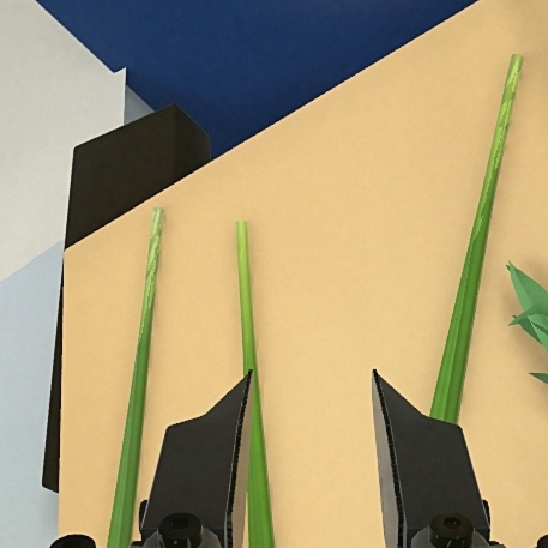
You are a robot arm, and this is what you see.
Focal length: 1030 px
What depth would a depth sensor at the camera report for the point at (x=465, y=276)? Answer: 334 mm
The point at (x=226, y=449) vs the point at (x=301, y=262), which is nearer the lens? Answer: The point at (x=226, y=449)
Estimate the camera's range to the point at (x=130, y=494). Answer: 368 mm
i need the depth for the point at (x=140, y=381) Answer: 389 mm
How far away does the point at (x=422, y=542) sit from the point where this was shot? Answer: 131 mm
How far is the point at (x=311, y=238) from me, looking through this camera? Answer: 381 mm
